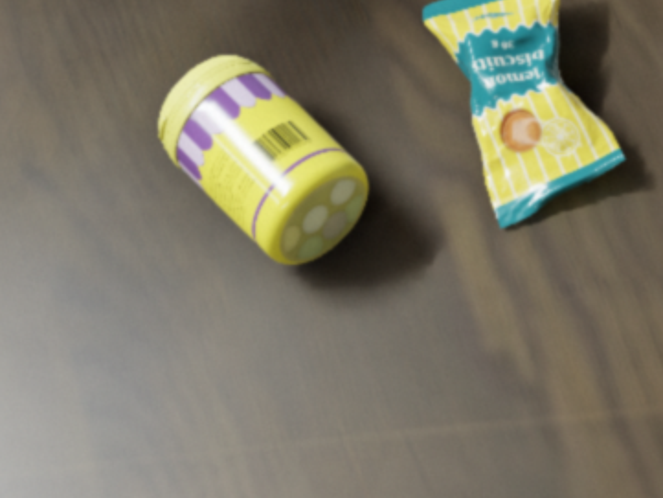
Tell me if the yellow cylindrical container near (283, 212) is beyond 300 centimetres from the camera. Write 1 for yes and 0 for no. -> 0
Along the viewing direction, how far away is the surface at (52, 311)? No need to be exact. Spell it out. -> One hundred ninety-one centimetres
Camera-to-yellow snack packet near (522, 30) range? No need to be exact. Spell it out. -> One hundred ninety-one centimetres
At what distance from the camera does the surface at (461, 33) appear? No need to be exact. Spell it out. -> One hundred ninety-one centimetres
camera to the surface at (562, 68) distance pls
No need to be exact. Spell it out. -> One hundred ninety-three centimetres
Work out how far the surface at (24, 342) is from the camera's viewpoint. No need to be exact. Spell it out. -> One hundred ninety centimetres
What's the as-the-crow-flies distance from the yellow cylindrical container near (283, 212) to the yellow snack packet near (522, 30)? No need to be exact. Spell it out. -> Fifteen centimetres
